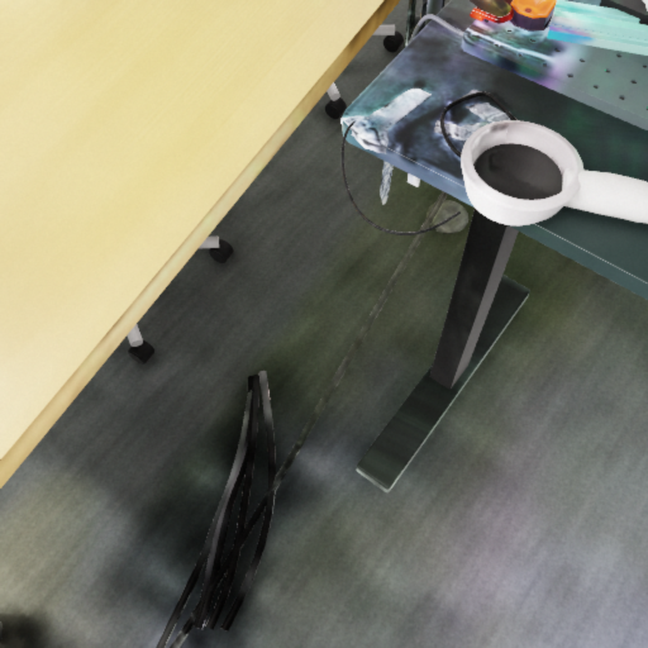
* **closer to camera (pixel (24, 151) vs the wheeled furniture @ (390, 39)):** Pixel (24, 151).
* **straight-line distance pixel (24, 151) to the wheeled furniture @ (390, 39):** 174.4 cm.
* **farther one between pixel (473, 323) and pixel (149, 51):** Pixel (473, 323).
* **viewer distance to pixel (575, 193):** 56.0 cm.
